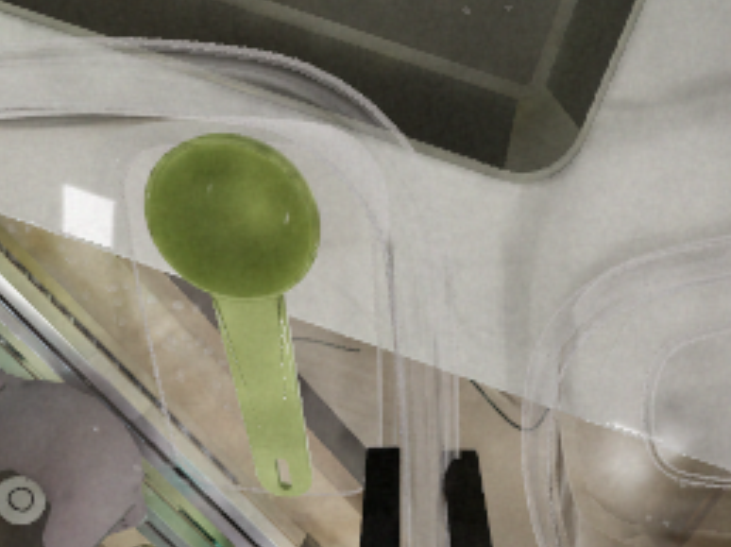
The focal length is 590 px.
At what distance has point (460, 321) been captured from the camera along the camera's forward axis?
23.9cm

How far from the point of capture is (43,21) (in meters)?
0.246

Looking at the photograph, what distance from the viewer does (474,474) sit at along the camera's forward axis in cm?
10.5

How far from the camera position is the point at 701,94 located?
0.624 feet

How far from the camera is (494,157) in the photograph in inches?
9.91

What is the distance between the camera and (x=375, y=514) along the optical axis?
0.099 meters

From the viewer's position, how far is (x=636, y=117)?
0.197m

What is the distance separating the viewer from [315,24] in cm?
43.9
